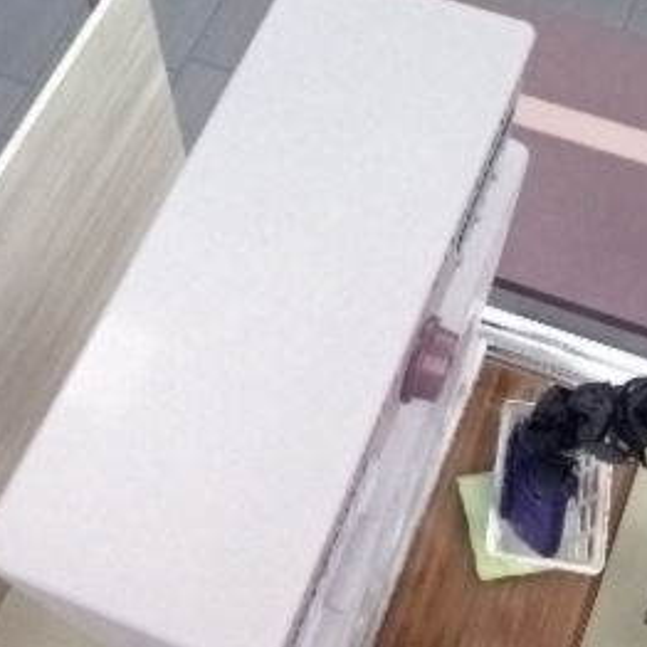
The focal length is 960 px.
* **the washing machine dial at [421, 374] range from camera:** 49cm.
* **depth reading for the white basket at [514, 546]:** 88cm.
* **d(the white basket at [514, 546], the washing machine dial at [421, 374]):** 44cm.
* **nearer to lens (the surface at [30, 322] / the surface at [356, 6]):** The surface at [356, 6].
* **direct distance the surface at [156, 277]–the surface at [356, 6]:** 20cm.
